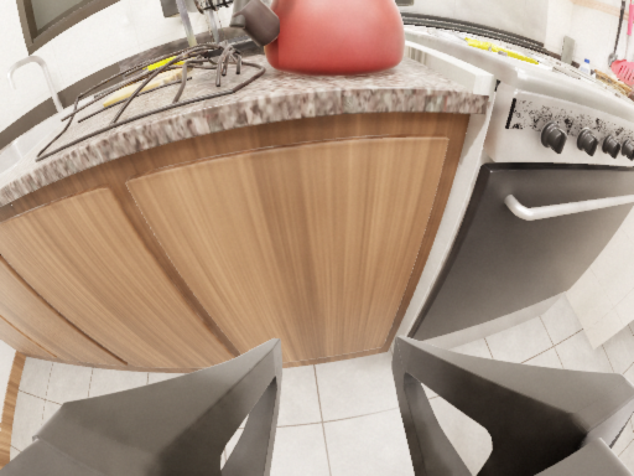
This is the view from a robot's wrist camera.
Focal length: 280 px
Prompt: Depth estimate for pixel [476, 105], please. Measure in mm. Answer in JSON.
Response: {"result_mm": 264}

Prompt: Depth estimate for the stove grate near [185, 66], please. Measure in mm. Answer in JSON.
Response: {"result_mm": 305}

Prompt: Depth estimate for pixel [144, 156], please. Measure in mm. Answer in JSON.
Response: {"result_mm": 288}

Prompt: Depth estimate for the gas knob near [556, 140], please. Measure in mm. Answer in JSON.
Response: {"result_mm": 238}

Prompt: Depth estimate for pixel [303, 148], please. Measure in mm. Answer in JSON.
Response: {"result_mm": 306}

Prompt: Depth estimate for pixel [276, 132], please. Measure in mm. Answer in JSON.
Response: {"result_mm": 299}

